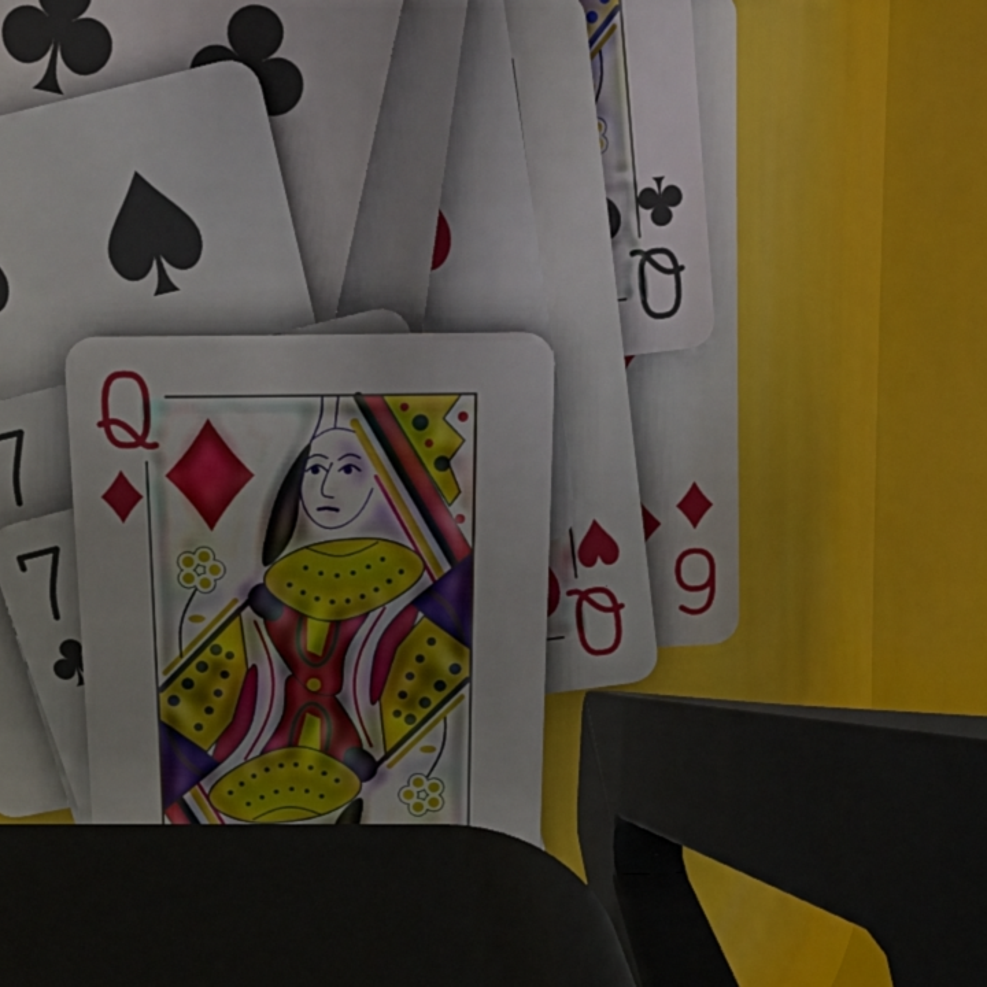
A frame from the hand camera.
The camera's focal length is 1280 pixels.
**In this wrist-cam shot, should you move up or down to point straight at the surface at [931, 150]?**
Up

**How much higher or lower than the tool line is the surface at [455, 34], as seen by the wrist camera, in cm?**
Up 6.8 centimeters

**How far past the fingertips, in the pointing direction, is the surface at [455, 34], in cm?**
4.3 centimeters

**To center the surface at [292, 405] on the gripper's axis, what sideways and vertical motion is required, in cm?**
Right 0.4 centimeters, then up 2.8 centimeters

